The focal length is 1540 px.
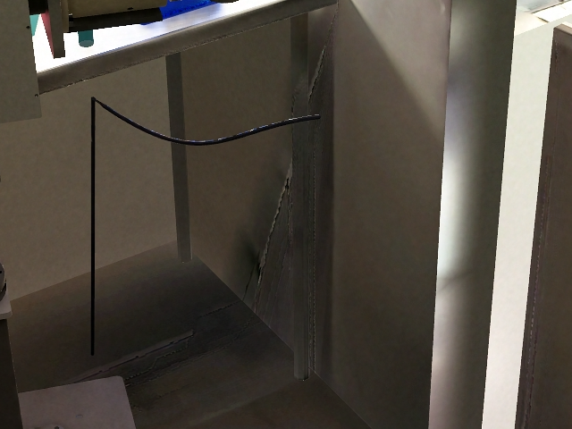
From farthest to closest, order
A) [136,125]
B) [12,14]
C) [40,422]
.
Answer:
[40,422], [136,125], [12,14]

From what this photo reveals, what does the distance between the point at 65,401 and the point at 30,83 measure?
83.0 cm

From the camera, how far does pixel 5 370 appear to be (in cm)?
225.3

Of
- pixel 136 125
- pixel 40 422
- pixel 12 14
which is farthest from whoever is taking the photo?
pixel 40 422

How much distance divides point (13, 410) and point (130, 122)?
0.472 meters

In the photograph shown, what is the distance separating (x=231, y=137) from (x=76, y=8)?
0.379 m

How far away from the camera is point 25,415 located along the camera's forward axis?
2614mm

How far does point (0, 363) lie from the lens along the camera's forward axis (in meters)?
2.243

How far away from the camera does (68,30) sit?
6.512 feet

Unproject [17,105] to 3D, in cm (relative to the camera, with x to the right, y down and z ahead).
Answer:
(-34.6, -14.1, 198.3)

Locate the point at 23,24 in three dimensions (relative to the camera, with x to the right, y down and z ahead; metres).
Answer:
(-0.327, -0.237, 1.923)

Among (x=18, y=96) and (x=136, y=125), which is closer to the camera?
(x=18, y=96)

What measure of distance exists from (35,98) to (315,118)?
1.461ft

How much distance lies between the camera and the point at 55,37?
1948 mm

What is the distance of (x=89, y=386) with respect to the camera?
267.2 centimetres

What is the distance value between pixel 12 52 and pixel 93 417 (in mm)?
862

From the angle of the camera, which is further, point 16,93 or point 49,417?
point 49,417

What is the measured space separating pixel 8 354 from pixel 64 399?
0.423 m

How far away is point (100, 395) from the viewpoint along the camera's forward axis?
265.3cm

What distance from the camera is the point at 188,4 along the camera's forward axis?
247.6 centimetres

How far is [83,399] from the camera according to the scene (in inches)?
104.15

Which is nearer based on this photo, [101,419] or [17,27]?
[17,27]

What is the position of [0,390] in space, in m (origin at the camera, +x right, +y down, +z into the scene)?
(-0.420, 0.259, 2.270)
